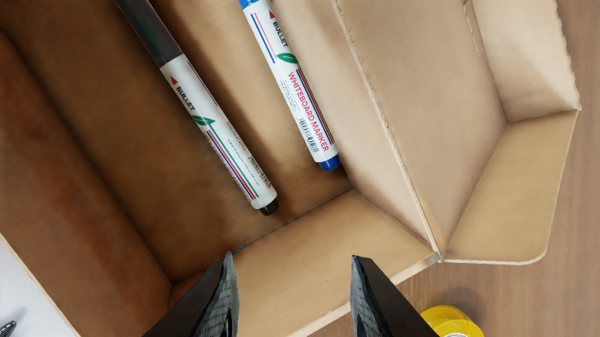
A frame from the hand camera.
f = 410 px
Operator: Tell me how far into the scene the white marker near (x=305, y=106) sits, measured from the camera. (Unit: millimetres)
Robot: Around 227 mm.
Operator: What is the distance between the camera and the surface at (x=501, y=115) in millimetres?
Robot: 252 mm or so.
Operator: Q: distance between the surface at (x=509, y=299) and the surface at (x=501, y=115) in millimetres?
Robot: Best guess: 152 mm.
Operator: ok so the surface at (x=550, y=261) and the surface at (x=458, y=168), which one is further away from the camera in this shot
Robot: Probably the surface at (x=550, y=261).
